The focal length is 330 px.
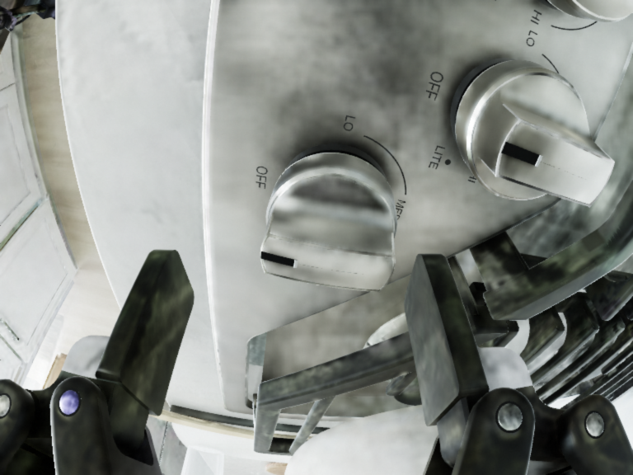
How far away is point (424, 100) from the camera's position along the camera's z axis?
0.09m

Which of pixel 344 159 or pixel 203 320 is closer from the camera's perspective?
pixel 344 159

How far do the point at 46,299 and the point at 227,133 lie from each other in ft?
5.39

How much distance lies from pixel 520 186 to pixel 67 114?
174mm

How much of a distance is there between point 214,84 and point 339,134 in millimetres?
45

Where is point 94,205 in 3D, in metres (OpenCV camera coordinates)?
(-0.111, -0.016, 0.137)

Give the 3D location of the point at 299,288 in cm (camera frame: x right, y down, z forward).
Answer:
(-0.8, 2.4, 15.5)

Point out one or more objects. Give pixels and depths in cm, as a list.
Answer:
- hob grate [368,371]: 14.3 cm
- stove knob [315,227]: 9.1 cm

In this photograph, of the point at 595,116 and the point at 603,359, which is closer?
the point at 595,116

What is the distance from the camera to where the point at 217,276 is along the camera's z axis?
157 millimetres

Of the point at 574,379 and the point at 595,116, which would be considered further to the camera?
the point at 574,379

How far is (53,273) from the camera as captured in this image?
120.5 cm

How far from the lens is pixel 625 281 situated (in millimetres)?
116

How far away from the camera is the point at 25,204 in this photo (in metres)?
0.98

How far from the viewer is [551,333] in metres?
0.13

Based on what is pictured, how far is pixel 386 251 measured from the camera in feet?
0.29

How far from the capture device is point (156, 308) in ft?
0.22

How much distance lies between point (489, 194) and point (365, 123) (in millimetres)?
56
